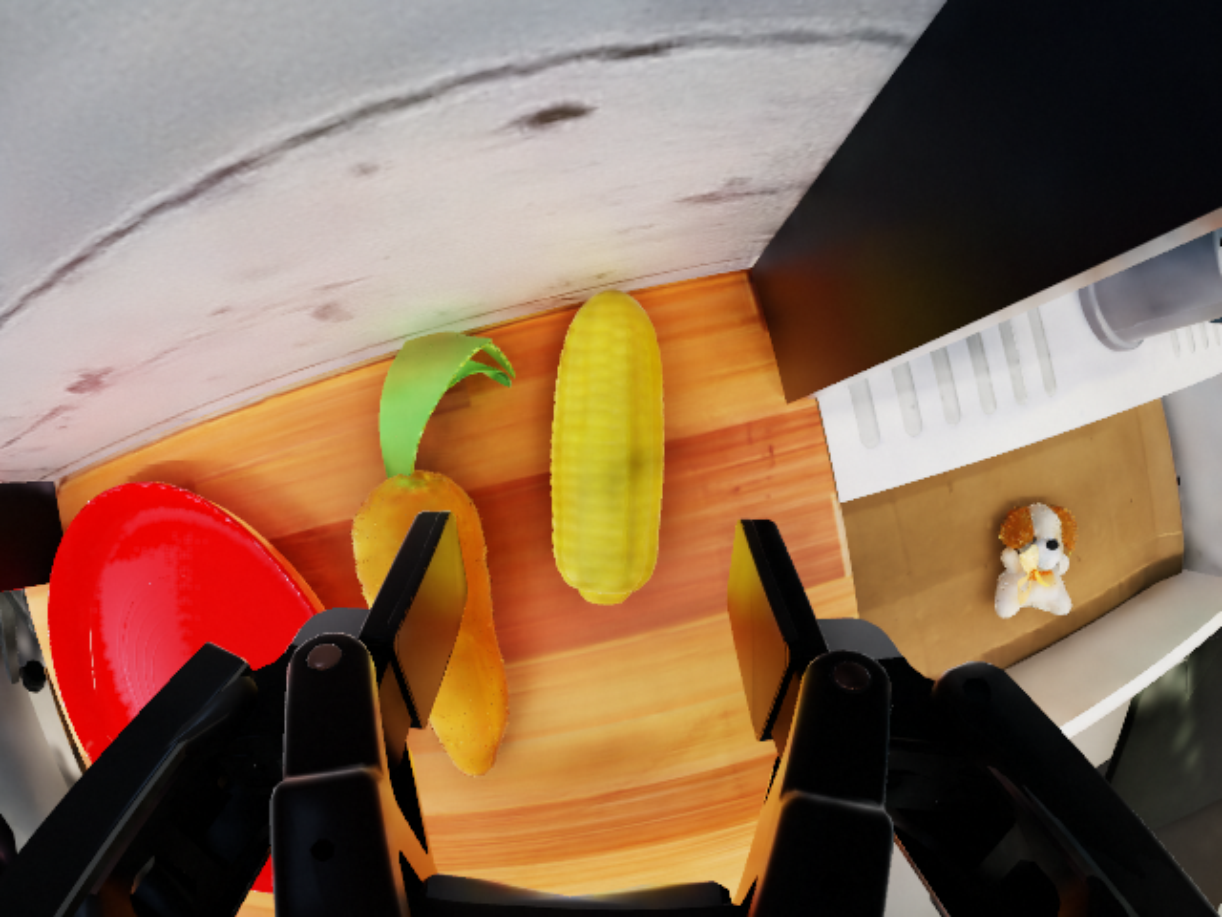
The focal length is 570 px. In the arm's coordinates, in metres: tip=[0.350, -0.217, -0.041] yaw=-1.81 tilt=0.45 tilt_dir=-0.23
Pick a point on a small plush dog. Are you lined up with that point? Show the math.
Small plush dog: at (1037, 541)
Going straight down, the gripper lands at: (600, 521)
Offset right in the picture ~ 0.237 m
Offset up in the picture ~ -0.030 m
Picture right, in the arm's axes = (cos(yaw), sin(yaw)) = (cos(-1.81), sin(-1.81)) = (-0.237, -0.972)
Picture up, in the arm's axes = (-sin(yaw), cos(yaw)) = (0.972, -0.237)
Move = offset right * picture right + offset up * picture up = 0.237 * (-0.237, -0.972) + (-0.030) * (0.972, -0.237) = (-0.085, -0.223) m
Goal = tip + move = (0.350, -0.217) + (-0.085, -0.223) = (0.265, -0.440) m
Length of the move = sqrt((-0.085)**2 + (-0.223)**2) = 0.239 m
Lined up (within 0.02 m)? 0.239 >= 0.02, so no
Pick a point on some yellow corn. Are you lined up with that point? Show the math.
Yellow corn: at (617, 505)
Going straight down, the gripper lands at: (600, 521)
Offset right in the picture ~ 0.005 m
Offset up in the picture ~ 0.004 m
Picture right, in the arm's axes = (cos(yaw), sin(yaw)) = (cos(-1.81), sin(-1.81)) = (-0.237, -0.972)
Picture up, in the arm's axes = (-sin(yaw), cos(yaw)) = (0.972, -0.237)
Move = offset right * picture right + offset up * picture up = 0.005 * (-0.237, -0.972) + 0.004 * (0.972, -0.237) = (0.003, -0.006) m
Goal = tip + move = (0.350, -0.217) + (0.003, -0.006) = (0.353, -0.223) m
Length of the move = sqrt(0.003**2 + (-0.006)**2) = 0.007 m
Lined up (within 0.02 m)? 0.007 < 0.02, so yes
